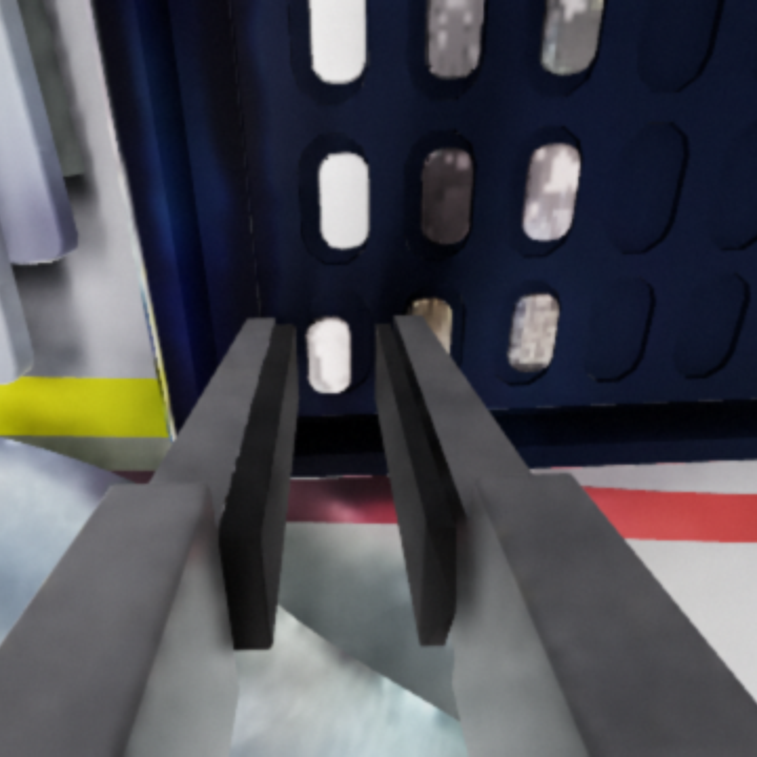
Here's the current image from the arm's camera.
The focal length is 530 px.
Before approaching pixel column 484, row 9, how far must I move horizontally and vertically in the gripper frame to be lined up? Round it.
right 2 centimetres and up 5 centimetres
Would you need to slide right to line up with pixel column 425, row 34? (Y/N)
Y
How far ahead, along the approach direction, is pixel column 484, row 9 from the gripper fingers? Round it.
1 centimetre
